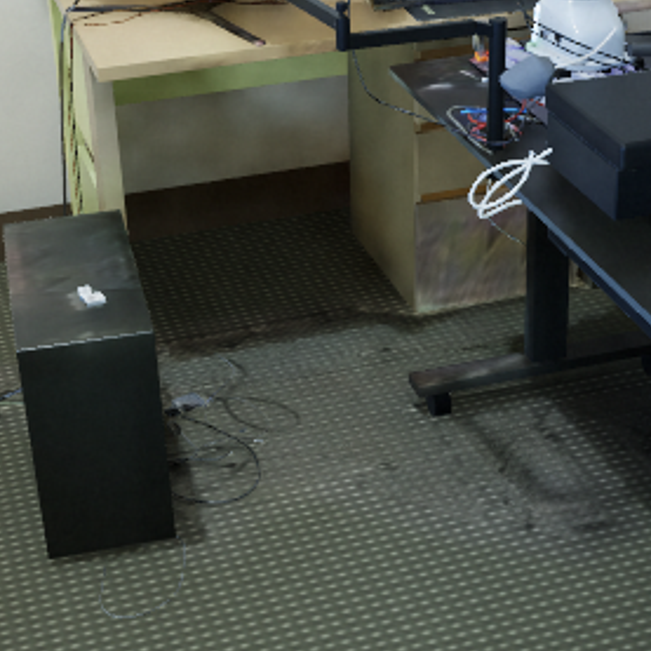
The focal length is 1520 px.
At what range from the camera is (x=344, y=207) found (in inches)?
165.51

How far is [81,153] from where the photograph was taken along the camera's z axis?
368.2 cm

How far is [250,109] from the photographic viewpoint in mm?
3994

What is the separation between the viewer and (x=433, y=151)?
3.441 meters

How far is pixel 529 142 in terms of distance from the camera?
259.0cm

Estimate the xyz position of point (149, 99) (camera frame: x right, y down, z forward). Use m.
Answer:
(-0.436, -0.559, 3.752)

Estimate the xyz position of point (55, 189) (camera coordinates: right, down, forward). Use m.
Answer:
(-0.700, -0.353, 3.931)

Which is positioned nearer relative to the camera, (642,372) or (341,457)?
(341,457)

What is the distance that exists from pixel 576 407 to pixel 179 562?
947 mm

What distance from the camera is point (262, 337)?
3567mm

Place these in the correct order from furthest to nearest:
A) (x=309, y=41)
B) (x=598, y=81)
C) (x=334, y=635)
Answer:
(x=309, y=41), (x=334, y=635), (x=598, y=81)

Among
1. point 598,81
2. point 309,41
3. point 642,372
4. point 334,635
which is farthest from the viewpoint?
point 642,372

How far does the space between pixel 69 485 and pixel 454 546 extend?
2.348 feet

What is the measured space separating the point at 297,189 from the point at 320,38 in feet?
3.669

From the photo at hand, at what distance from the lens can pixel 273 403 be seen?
330.4cm

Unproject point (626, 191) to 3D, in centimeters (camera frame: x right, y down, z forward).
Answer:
(45.2, -20.1, 227.9)

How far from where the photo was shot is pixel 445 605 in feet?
8.812

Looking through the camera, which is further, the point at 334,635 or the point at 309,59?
the point at 309,59

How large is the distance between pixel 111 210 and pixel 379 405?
71.1 cm

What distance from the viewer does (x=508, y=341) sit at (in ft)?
11.505

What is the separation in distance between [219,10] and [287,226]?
0.979 meters

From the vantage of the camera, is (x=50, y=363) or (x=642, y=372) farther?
(x=642, y=372)

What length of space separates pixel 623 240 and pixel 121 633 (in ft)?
3.640
